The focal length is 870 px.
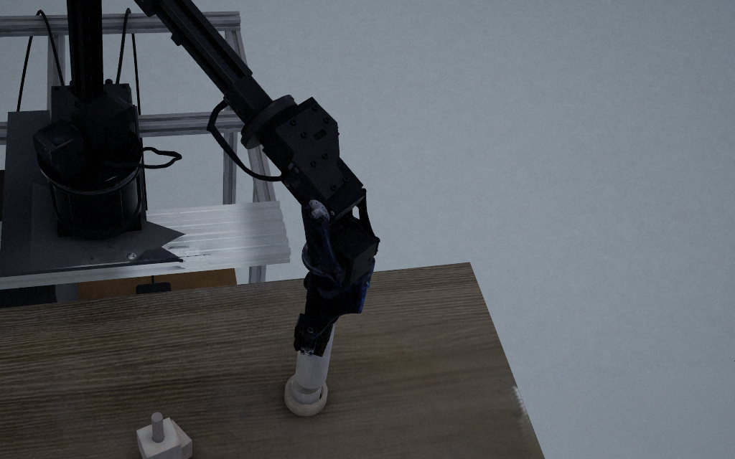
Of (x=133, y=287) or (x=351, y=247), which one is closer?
(x=351, y=247)

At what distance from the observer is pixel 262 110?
0.62 metres

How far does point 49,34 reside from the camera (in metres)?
1.13

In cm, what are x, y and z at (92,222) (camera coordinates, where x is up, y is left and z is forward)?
(0.7, 28.5, 90.4)

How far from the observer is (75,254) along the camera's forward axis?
909 millimetres

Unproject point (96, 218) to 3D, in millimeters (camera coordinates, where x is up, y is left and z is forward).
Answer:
(12, 280, 900)

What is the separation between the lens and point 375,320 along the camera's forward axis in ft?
3.01

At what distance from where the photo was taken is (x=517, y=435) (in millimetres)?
850

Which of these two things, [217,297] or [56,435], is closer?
[56,435]

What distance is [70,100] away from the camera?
0.82 meters

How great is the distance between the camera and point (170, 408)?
820mm

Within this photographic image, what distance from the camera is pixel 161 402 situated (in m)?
0.82

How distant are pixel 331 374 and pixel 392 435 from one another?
8.8 cm

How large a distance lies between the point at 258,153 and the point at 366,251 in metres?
0.48

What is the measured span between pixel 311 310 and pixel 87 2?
31.5 centimetres

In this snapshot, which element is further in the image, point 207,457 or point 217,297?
point 217,297

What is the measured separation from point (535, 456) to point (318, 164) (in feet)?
1.29

